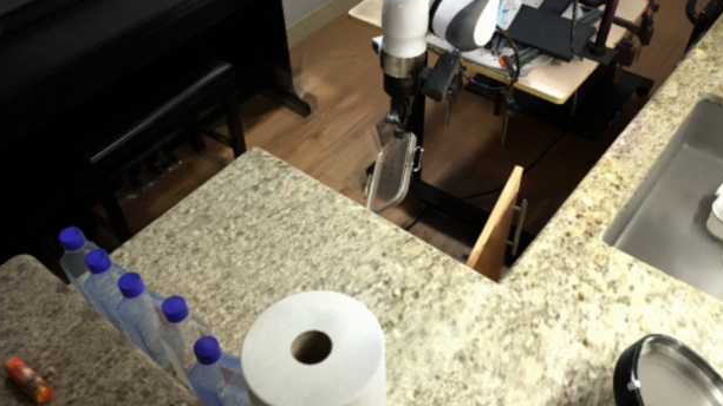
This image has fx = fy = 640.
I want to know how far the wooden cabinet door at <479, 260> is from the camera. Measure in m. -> 1.31
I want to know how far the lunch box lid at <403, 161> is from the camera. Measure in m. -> 1.35
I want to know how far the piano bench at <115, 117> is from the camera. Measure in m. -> 1.95
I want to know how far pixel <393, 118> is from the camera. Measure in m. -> 1.31
